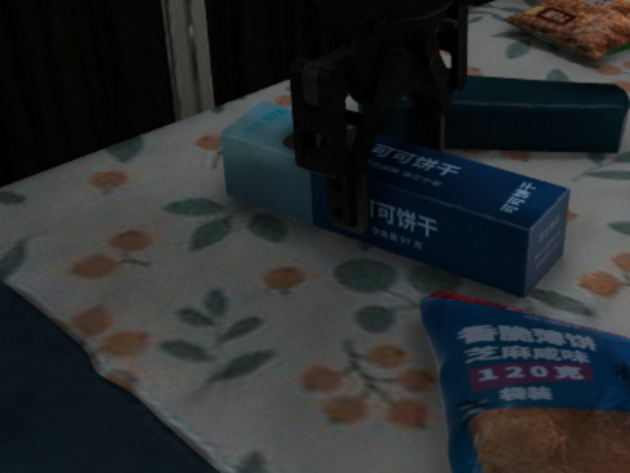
Which is farther away in this picture, the dark teal container seen at (537, 114) or the blue snack bag seen at (547, 443)? Answer: the dark teal container
What distance is point (478, 200) from the camera at (mm)? Answer: 523 mm
Can you tell how far point (454, 189) is from the camera (mm)? Answer: 534 mm
Tell me if point (506, 269) is nearer to the camera than 900 mm. Answer: yep
Depth-wise, which is further back, point (464, 46) or point (123, 415)? Answer: point (464, 46)
i need the depth for point (59, 458)
I need it in mm. Answer: 444 mm
Estimate how far from the lens point (17, 358) is. I need it in mm. Answer: 503 mm
